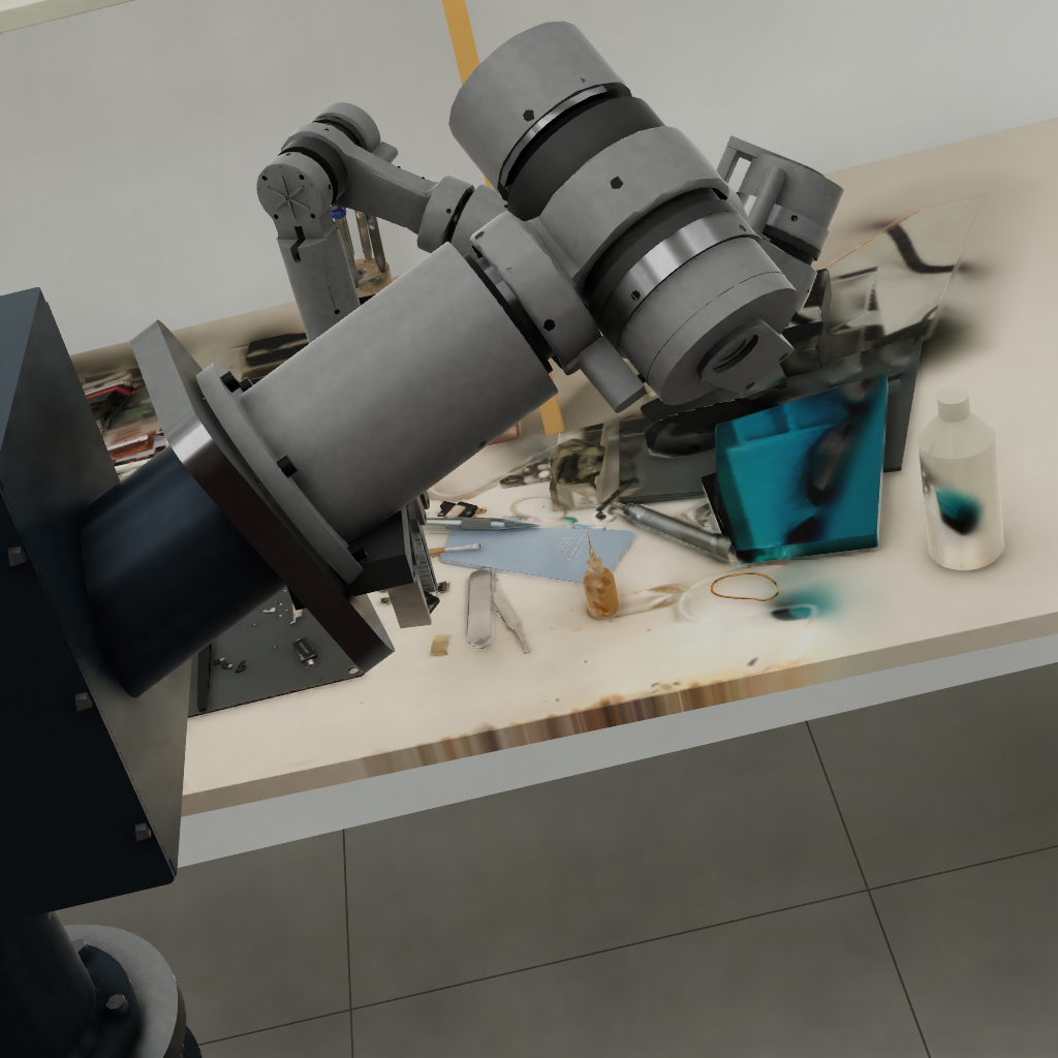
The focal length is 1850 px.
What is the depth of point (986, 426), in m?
1.291
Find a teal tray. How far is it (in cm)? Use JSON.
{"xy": [817, 458], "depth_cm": 145.4}
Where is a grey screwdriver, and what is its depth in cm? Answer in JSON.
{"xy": [719, 546], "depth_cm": 140.3}
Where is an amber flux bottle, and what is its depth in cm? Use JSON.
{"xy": [607, 597], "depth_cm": 136.9}
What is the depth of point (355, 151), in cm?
118.1
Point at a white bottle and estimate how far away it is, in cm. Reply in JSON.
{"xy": [957, 515], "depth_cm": 130.9}
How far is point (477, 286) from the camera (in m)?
0.769
